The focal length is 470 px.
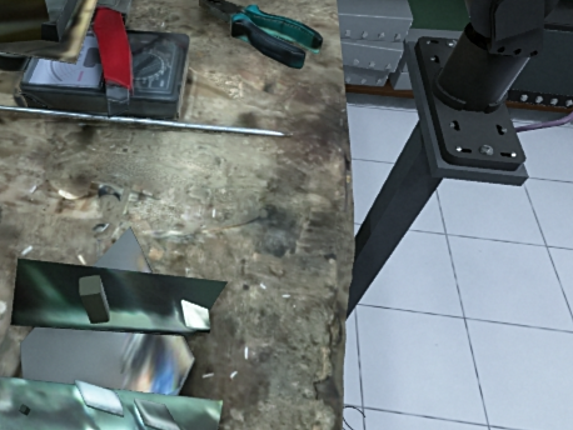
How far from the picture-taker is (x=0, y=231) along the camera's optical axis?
342 millimetres

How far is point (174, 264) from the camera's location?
358mm

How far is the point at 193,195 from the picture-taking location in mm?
409

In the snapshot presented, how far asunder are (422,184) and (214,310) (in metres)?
0.365

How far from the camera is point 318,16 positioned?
63.8 cm

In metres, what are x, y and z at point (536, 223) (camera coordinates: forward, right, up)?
(1.758, 0.748, -0.049)

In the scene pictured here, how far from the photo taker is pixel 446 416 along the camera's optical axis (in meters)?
1.240

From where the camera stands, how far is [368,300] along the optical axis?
142.0cm

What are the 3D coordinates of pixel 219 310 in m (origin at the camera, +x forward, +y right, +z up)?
(0.341, -0.052, -0.072)

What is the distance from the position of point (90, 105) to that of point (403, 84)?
5.344 feet

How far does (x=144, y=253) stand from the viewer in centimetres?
35.9

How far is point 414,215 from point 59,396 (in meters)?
0.511

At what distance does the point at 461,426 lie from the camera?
123.2 cm

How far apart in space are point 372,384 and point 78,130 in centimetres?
104.9
